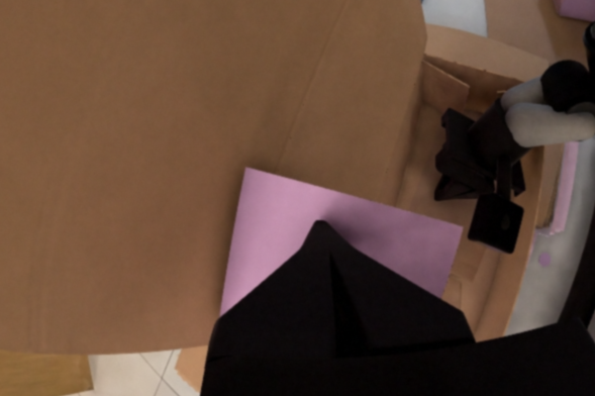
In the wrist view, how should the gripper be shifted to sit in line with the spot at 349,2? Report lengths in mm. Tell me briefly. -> 23 millimetres to the right and 94 millimetres up, roughly.
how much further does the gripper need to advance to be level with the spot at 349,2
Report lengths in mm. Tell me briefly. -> Roughly 115 millimetres ahead of the tips.
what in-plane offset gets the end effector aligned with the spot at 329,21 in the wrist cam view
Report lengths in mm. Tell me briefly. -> Needs 10 millimetres to the right and 80 millimetres up to point at the spot at 329,21.
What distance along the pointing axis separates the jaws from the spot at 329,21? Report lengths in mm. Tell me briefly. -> Estimated 97 millimetres.
